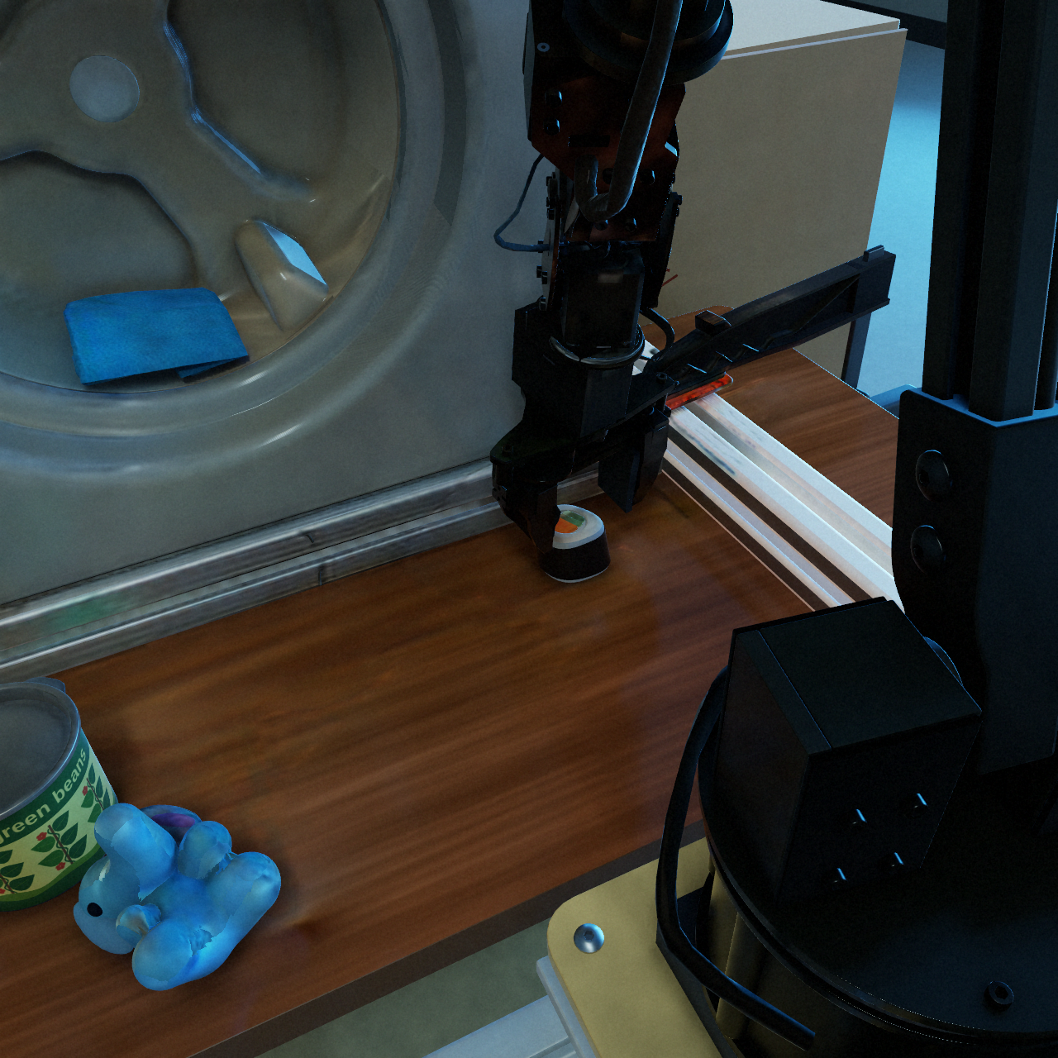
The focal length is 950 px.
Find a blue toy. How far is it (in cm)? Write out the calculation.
Position in the image: (177, 906)
Endpoints: (94, 826), (235, 946)
Size in pixels = sqrt((235 - 94)^2 + (946 - 826)^2) = 185 px
Real size: about 6.3 cm
Depth = focal length * real size / size in pixels = 950 * 6.3 / 185 = 32.4 cm
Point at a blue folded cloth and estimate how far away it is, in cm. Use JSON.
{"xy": [160, 332], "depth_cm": 44.7}
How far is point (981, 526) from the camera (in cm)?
15.2
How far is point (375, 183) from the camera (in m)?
0.450
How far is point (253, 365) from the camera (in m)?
0.449
